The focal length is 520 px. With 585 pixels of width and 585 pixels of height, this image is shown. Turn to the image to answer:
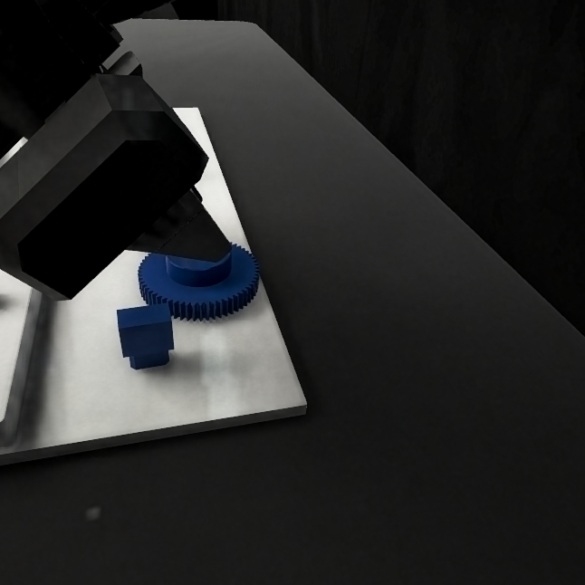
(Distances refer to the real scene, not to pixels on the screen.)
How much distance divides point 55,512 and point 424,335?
18.0 cm

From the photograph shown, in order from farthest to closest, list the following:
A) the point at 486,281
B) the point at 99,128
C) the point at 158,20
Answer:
the point at 158,20
the point at 486,281
the point at 99,128

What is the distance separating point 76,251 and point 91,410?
9.0 cm

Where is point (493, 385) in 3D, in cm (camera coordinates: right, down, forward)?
(9.2, 4.3, 24.2)

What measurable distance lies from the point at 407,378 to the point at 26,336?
0.557 feet

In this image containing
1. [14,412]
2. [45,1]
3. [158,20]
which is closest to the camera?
[45,1]

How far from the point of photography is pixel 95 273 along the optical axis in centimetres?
14.7

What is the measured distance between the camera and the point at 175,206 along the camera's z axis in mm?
207

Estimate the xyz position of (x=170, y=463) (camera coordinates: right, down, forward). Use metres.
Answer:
(-0.046, 0.064, 0.198)

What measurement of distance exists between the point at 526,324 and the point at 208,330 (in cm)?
16.8

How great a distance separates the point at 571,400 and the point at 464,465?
7.0 cm

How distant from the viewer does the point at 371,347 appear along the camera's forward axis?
0.257 meters

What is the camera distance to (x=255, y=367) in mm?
232

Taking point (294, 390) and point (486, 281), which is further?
point (486, 281)

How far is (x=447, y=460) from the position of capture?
207 mm

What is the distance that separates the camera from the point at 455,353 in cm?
25.7

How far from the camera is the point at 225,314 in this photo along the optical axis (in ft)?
0.845

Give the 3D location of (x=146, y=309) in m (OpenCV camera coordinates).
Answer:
(-0.061, 0.007, 0.217)

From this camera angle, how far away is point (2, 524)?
17.5 cm

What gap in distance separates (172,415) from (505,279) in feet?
0.696

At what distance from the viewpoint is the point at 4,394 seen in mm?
193

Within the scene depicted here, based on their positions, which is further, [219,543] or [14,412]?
[14,412]

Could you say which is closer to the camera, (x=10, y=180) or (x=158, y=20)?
(x=10, y=180)
